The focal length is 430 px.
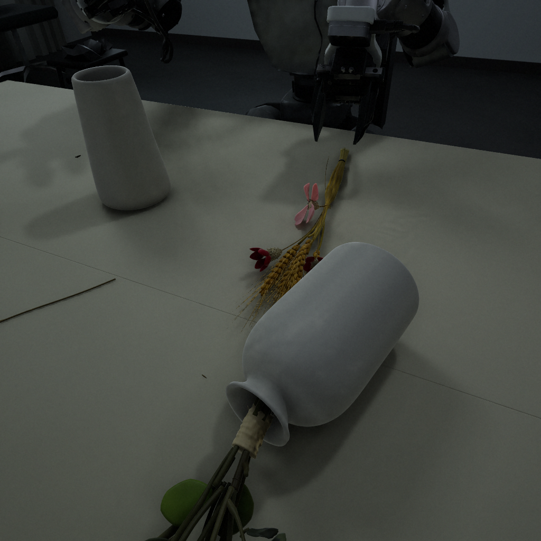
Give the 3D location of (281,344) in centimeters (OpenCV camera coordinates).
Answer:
(0.6, 4.2, 23.9)

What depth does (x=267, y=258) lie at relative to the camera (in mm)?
377

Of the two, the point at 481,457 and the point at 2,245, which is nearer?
the point at 481,457

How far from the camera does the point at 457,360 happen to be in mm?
314

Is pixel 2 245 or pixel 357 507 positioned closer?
pixel 357 507

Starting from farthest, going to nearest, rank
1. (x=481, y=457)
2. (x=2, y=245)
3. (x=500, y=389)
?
(x=2, y=245) > (x=500, y=389) > (x=481, y=457)

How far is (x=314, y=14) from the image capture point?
659mm

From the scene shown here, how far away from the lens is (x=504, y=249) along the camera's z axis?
41.0 cm

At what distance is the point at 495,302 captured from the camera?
35.7 centimetres

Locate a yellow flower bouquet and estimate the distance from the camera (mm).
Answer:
(298, 263), 367 mm

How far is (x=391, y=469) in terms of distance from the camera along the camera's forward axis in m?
0.256

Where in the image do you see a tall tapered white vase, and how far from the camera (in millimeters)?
[133, 174], 456 millimeters

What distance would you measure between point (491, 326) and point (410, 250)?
4.21 inches

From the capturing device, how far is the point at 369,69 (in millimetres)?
480

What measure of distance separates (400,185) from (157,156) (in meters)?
0.283

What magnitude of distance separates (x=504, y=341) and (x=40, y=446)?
0.336 meters

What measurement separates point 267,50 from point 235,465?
72.4cm

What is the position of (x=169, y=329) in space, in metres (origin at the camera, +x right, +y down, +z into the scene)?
(-0.082, 0.048, 0.346)

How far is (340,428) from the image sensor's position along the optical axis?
10.88 inches
